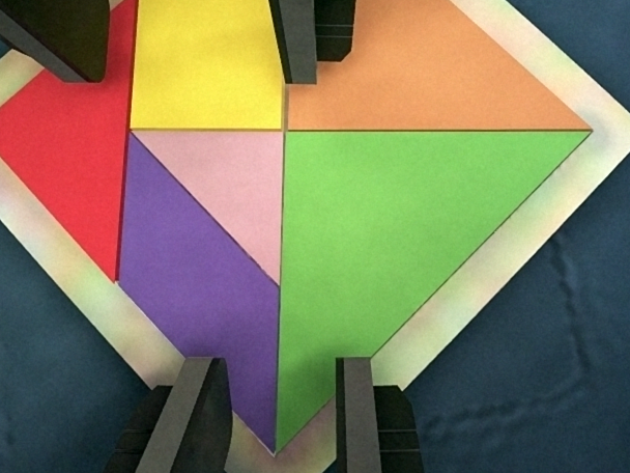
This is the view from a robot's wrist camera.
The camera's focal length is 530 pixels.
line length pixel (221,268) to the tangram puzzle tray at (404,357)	1.8 inches
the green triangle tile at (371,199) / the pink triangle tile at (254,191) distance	1.0 inches
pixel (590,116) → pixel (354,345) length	3.0 inches
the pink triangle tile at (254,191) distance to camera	4.7 inches
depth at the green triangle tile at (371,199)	4.7 inches
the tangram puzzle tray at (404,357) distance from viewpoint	4.5 inches
